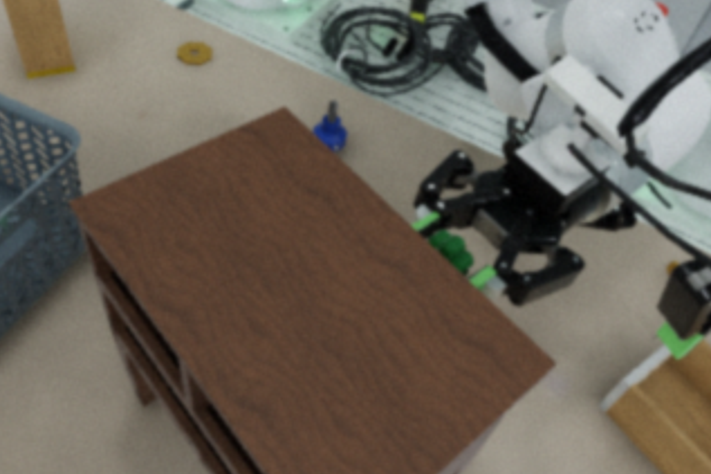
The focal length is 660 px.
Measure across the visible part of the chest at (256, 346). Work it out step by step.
Real size ≈ 19.0 cm
Opposite edges: (175, 424), (397, 213)
Apparent size = √((397 − 175)² + (424 − 213)²) = 306 px
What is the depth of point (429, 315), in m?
0.343
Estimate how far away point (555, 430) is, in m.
0.564
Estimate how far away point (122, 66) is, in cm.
79.1
